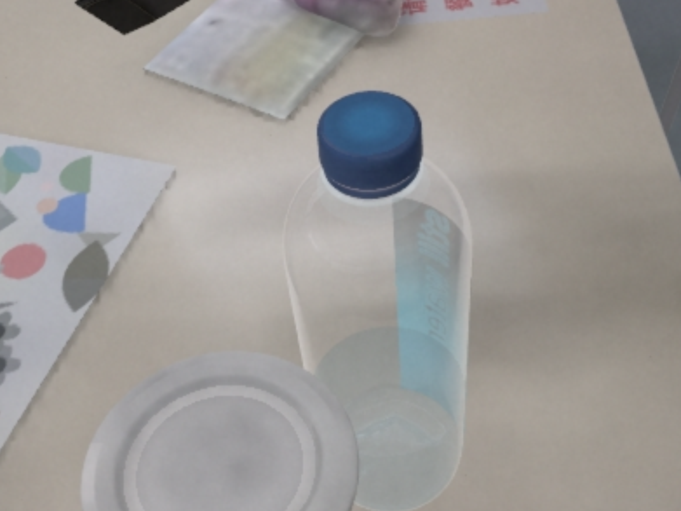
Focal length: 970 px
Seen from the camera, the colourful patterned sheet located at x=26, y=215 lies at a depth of 56.9 centimetres.
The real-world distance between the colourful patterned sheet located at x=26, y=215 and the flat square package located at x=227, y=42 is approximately 17.8 centimetres.
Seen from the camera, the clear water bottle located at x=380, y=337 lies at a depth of 32.0 centimetres.
